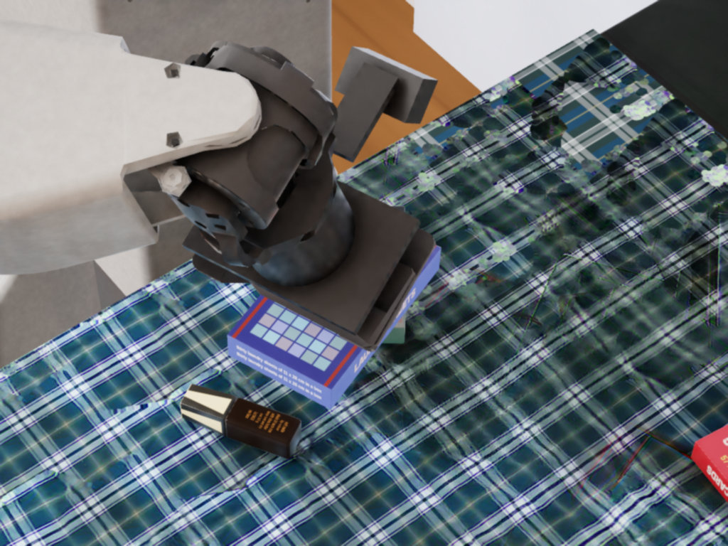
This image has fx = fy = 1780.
Work out whether point (661,265) or point (11,290) is the more distant one. Use a full sentence.
Of the pair point (661,265) and point (11,290), the one farther out is point (11,290).
Find which of point (589,178) and point (148,532) lies farther from the camera. Use a full sentence.
Comparing point (589,178) with point (148,532), the object at greater depth is point (589,178).
What's the spatial distance between point (11,290) and point (661,265)? Roughly is fine. Use a full sentence.
Measured in 3D, the distance from point (11,290) to point (661,265) is 63 centimeters.
how far away is point (589,178) from point (148,532)
Roughly is fine. Use a full sentence.
The direct distance between point (148,532) and point (589,178) works out to 39 centimeters.
